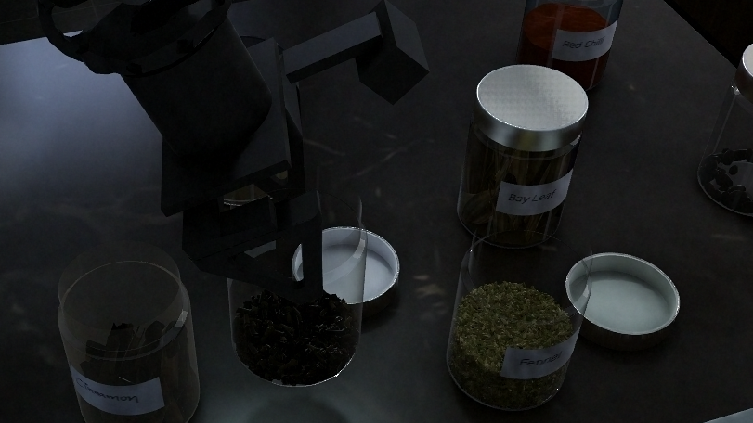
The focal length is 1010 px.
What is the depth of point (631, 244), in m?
0.765
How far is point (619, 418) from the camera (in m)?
0.655
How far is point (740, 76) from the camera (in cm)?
73.6
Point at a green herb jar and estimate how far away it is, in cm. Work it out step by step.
Position in the image: (543, 273)
Opposite edges: (493, 407), (542, 211)
Apparent size = sqrt((542 - 493)^2 + (407 - 211)^2) = 202 px
True size: about 13.1 cm
Depth = focal length * true size / apparent size = 1010 * 13.1 / 202 = 65.5 cm
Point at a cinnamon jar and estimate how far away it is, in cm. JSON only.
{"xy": [115, 315], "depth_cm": 66.8}
